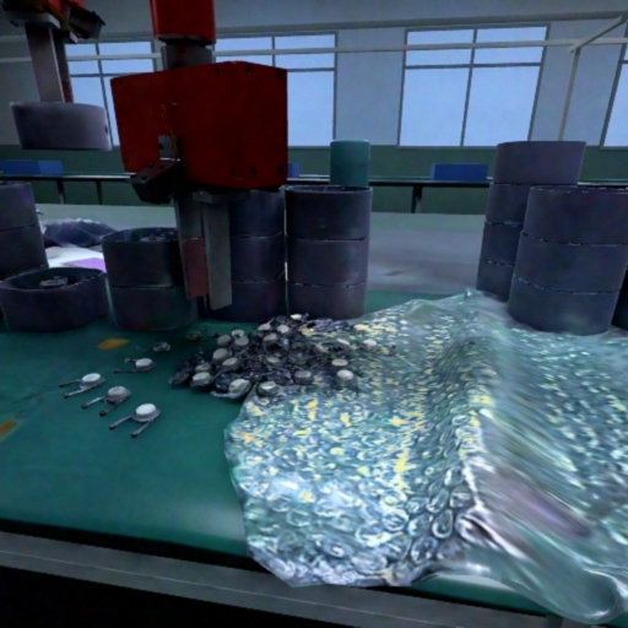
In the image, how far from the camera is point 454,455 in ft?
0.615

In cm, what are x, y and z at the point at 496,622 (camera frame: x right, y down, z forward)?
(28.4, 48.1, 64.2)

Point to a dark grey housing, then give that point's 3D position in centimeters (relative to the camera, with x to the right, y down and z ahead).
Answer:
(303, 214), at (-0.9, -8.9, 36.6)

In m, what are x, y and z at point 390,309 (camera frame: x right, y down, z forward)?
(0.078, -0.004, 0.421)

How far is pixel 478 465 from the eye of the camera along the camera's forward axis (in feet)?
0.583

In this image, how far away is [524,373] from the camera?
295 millimetres

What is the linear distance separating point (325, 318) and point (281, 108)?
183 mm

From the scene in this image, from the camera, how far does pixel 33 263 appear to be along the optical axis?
43.9 centimetres

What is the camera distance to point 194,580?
0.703m

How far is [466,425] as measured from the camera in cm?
20.7

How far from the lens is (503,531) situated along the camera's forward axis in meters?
0.152

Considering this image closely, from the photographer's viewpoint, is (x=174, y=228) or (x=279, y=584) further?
(x=279, y=584)

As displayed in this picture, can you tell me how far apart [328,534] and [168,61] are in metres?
0.313

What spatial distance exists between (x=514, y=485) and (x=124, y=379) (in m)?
0.263

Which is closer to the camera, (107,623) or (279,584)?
(279,584)

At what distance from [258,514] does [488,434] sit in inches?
4.56

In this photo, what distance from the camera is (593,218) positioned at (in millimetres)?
342
